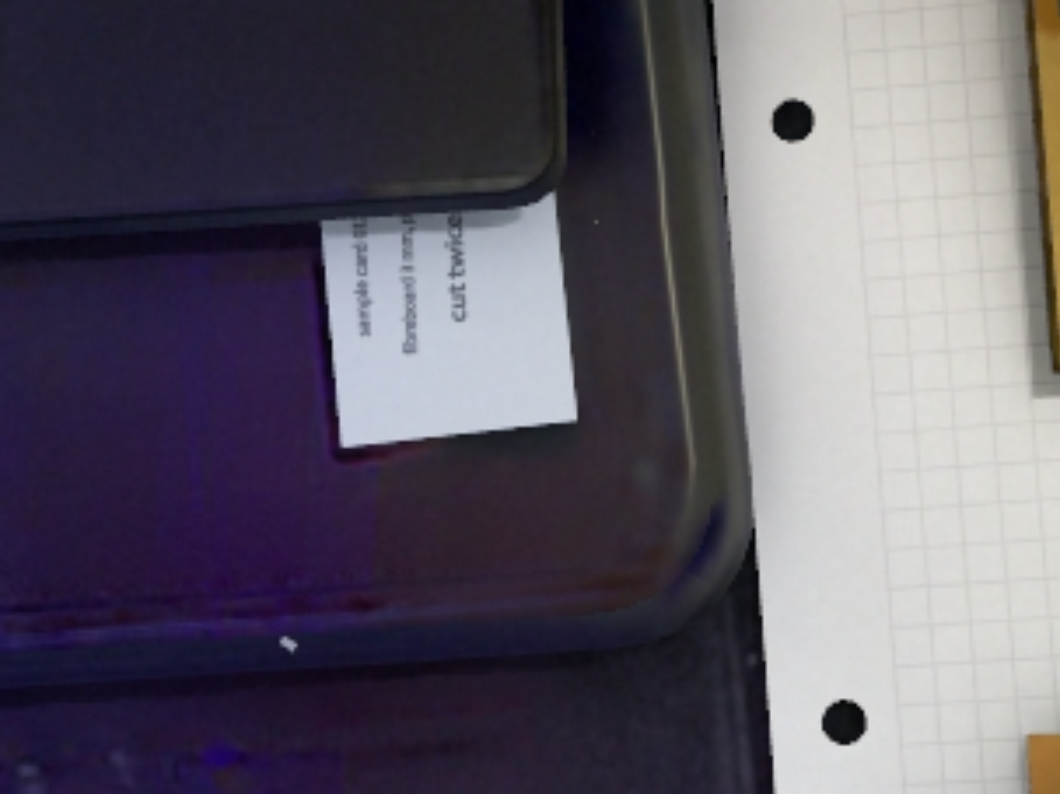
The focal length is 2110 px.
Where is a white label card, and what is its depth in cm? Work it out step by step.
Pixel: (463, 281)
Edge pixels: (332, 333), (566, 307)
Size in the image = sqrt((566 - 332)^2 + (333 - 307)^2) = 235 px
Actual size ≈ 3.0 cm
Depth = focal length * actual size / size in the image = 2110 * 3.0 / 235 = 26.9 cm
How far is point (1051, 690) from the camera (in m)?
0.27
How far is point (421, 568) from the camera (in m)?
0.27
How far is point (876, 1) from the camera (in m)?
0.28
